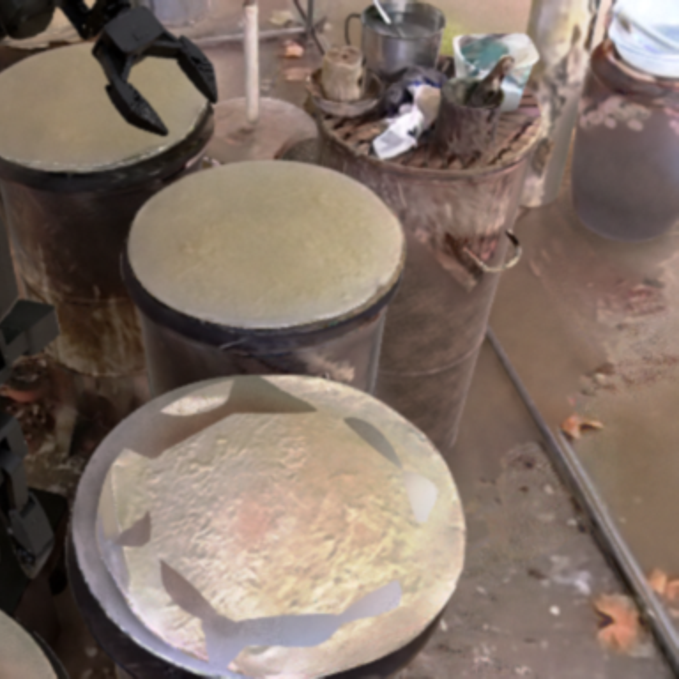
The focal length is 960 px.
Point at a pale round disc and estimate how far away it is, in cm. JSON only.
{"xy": [312, 246], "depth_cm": 134.5}
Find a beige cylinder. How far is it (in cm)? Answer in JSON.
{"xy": [350, 76], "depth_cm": 157.6}
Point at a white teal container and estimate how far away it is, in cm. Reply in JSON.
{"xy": [481, 57], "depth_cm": 154.9}
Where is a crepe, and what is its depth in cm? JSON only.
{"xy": [264, 547], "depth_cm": 98.8}
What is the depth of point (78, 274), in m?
1.690
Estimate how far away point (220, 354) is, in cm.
127.2
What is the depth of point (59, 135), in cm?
156.0
